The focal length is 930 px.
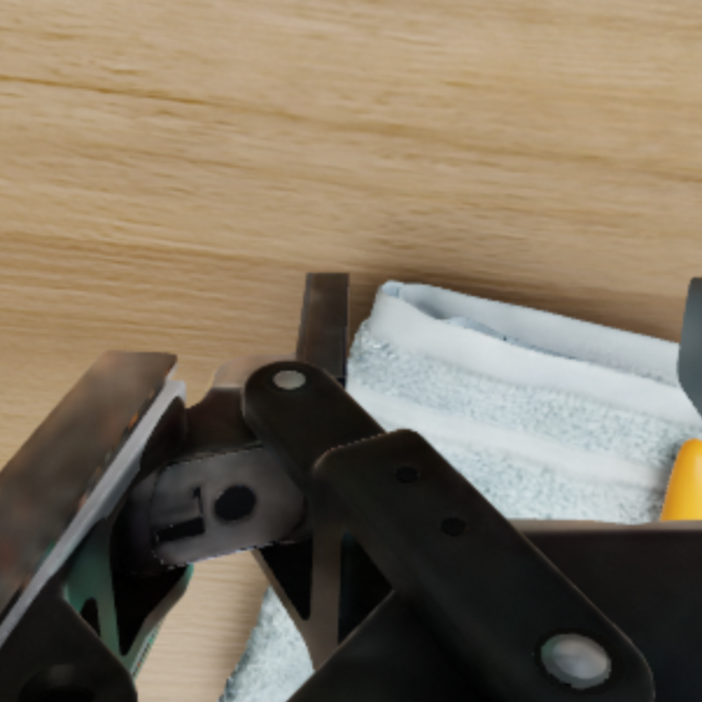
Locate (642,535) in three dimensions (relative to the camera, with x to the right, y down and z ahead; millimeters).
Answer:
(30, 19, 98)

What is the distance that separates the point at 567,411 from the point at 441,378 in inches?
1.64

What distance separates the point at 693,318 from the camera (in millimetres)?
162

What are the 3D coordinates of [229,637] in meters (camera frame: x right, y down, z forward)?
(-0.043, 0.101, 0.348)

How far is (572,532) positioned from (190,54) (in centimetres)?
20.2

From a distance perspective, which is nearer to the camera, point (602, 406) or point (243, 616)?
point (602, 406)

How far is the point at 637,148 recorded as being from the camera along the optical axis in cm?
27.0

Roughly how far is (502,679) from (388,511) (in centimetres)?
2.1

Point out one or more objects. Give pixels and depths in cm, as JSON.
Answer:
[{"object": "orange toy carrot", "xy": [698, 479], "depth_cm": 28.3}]

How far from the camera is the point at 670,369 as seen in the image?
296 mm

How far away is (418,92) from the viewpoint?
26.3 cm

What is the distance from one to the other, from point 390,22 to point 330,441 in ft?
0.587

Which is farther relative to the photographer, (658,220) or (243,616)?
(243,616)

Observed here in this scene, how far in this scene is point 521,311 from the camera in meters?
0.284

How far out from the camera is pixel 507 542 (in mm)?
87

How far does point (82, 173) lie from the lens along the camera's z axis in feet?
0.896

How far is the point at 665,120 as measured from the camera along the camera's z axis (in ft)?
0.875
